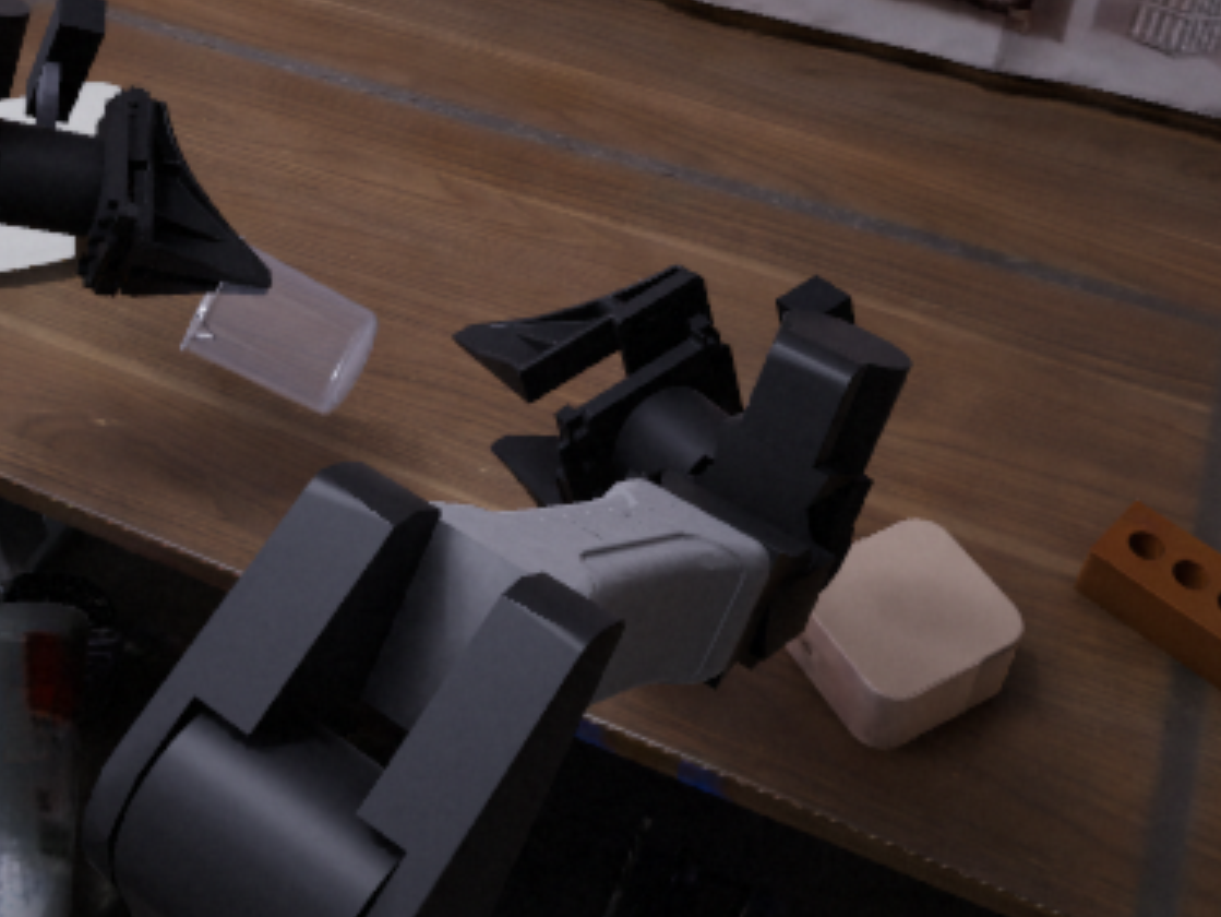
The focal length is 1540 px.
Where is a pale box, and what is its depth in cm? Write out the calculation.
Location: (934, 650)
Edges: (831, 703), (981, 567)
Apparent size = √((981 - 831)² + (703 - 567)²) = 202 px
Actual size ≈ 11.5 cm
Depth = focal length × actual size / apparent size = 1540 × 11.5 / 202 = 87.7 cm
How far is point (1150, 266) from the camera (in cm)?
113.3
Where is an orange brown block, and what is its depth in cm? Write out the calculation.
Location: (1176, 617)
Edges: (1150, 641), (1211, 550)
Apparent size = √((1211 - 1150)² + (641 - 550)²) = 110 px
Actual size ≈ 6.4 cm
Depth = focal length × actual size / apparent size = 1540 × 6.4 / 110 = 89.6 cm
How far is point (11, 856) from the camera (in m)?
1.415
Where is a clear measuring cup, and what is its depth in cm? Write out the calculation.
Location: (289, 338)
Edges: (258, 382), (310, 278)
Apparent size = √((310 - 258)² + (382 - 278)²) = 116 px
Actual size ≈ 6.7 cm
Depth = focal length × actual size / apparent size = 1540 × 6.7 / 116 = 88.9 cm
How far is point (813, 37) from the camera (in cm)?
134.7
